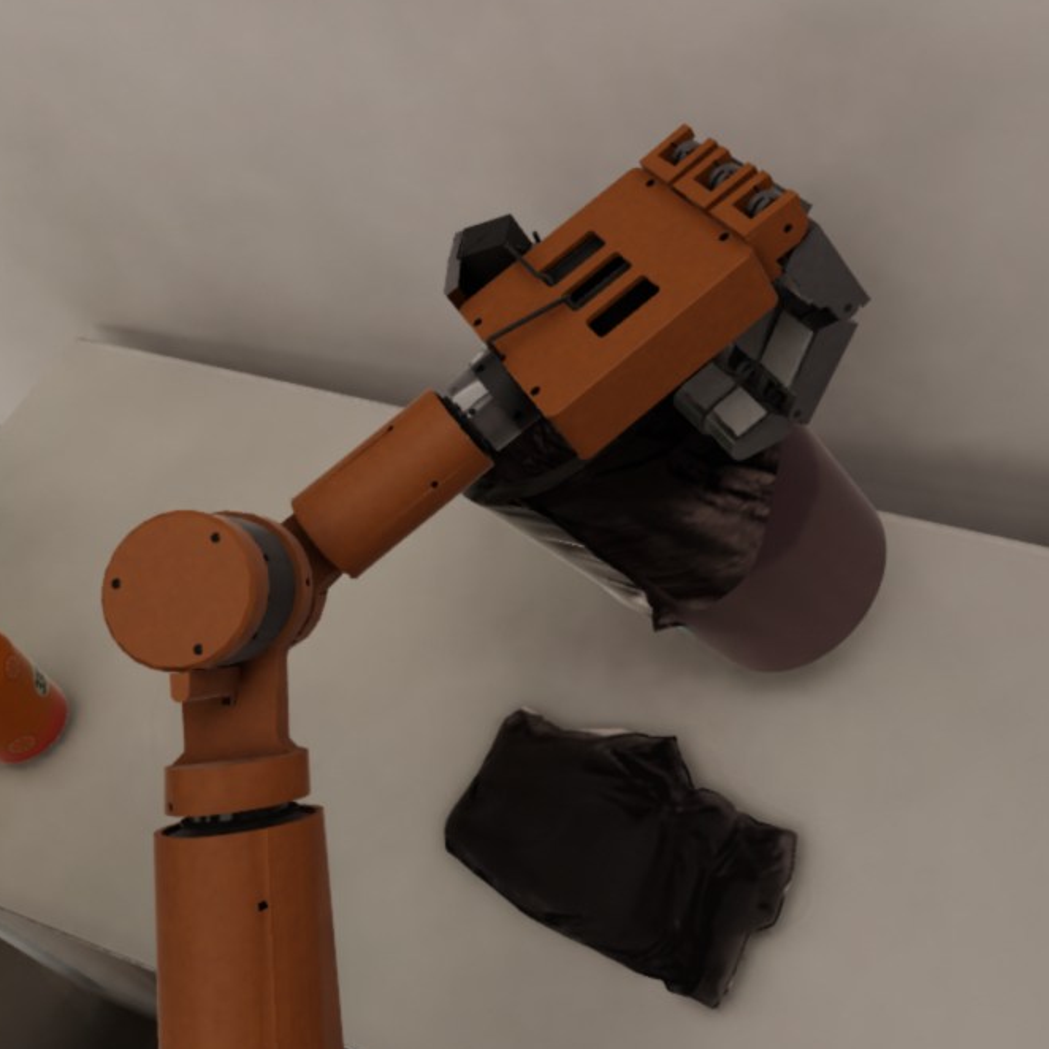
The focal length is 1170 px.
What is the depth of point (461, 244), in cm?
64.0
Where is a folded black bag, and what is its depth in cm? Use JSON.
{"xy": [678, 894], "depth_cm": 77.5}
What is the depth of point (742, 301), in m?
0.551
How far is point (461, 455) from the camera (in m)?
0.562
